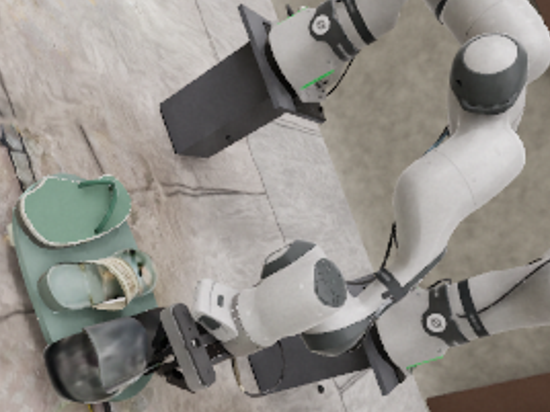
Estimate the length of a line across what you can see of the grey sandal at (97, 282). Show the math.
Physical size ≈ 8.3 cm
Endpoints: (93, 260), (103, 309)
Apparent size = sqrt((103 - 93)^2 + (309 - 260)^2) = 50 px
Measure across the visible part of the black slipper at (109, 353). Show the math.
Physical size ≈ 11.5 cm
Endpoints: (101, 324), (120, 393)
Apparent size = sqrt((120 - 101)^2 + (393 - 324)^2) = 72 px
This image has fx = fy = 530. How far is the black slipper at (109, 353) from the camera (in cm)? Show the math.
Distance = focal length * physical size / apparent size = 530 * 11.5 / 72 = 84.7 cm
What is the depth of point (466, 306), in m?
0.95
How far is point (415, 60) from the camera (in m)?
2.00
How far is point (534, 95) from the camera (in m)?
1.81
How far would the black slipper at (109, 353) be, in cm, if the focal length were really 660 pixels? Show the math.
Distance = focal length * physical size / apparent size = 660 * 11.5 / 72 = 105.4 cm
